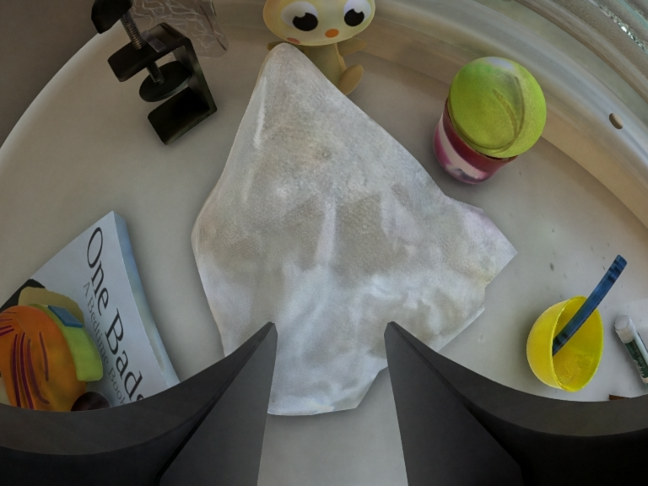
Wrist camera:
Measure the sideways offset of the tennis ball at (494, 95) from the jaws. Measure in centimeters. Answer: From here, 8.1 cm right.
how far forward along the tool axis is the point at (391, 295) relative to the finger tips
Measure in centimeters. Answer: That'd be 2.4 cm.
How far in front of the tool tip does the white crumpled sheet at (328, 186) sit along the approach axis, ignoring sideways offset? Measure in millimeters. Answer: 56 mm forward.
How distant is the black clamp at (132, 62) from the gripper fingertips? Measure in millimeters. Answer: That's about 188 mm.
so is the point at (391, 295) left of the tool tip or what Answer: no
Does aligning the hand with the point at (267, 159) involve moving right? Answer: no
